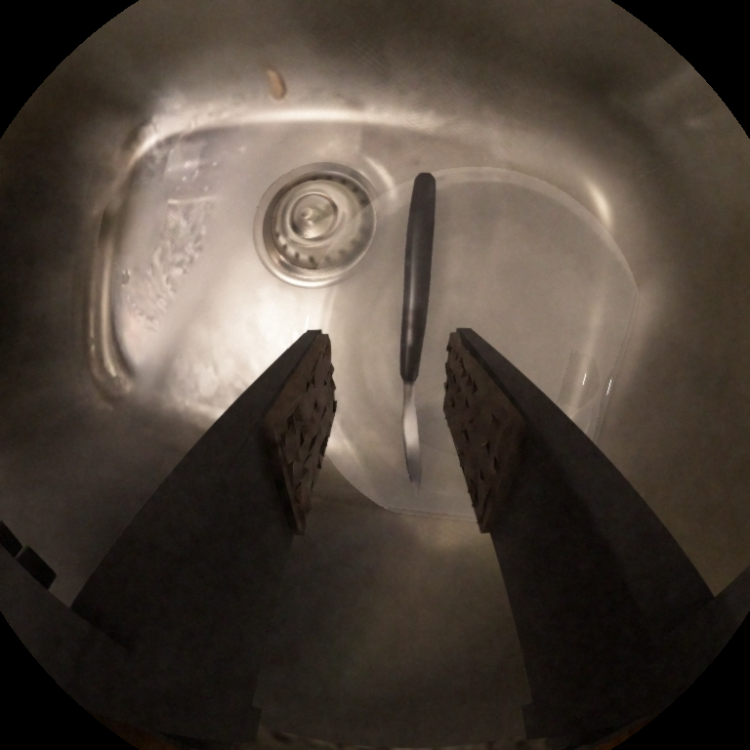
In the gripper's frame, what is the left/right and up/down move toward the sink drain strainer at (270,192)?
7.5 centimetres left, then 7.5 centimetres up.
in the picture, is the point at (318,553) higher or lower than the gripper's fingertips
Lower.
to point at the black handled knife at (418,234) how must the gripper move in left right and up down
1.5 centimetres right, then 4.1 centimetres up.
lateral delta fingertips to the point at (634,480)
14.4 centimetres right.
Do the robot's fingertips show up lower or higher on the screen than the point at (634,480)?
Higher.
